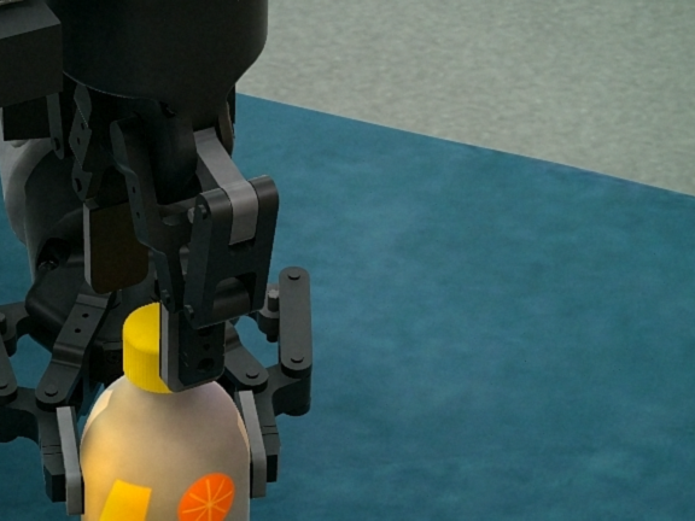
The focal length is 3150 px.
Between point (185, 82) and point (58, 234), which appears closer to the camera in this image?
point (185, 82)

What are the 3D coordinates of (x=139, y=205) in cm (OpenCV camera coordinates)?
(-6.9, -1.8, 104.0)

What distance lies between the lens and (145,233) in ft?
3.42

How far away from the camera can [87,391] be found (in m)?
1.19

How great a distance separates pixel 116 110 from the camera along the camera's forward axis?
1052mm

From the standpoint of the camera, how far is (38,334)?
3.983ft

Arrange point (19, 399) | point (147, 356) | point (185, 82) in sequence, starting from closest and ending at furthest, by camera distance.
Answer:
point (185, 82)
point (147, 356)
point (19, 399)

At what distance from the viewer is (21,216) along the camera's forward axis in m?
1.27

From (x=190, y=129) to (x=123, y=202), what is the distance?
10.1cm

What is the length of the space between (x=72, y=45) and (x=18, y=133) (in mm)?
213

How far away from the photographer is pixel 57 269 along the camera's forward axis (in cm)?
122.0

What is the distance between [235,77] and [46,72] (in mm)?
76

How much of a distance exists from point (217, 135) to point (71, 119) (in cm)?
9.9

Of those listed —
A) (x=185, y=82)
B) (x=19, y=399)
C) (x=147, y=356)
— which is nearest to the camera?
(x=185, y=82)

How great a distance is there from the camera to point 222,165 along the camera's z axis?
101.3cm

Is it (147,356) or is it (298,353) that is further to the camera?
(298,353)

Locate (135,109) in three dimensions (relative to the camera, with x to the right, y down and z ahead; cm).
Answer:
(-7.0, -5.0, 103.6)

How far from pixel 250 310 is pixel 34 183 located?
0.23 meters

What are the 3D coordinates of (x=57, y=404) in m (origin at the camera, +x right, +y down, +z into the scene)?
(-0.107, 0.053, 1.162)

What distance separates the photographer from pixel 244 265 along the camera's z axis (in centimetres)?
102.4

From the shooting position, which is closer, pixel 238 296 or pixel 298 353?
pixel 238 296

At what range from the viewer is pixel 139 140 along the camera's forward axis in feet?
3.38

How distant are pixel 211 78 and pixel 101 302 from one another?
0.683 ft
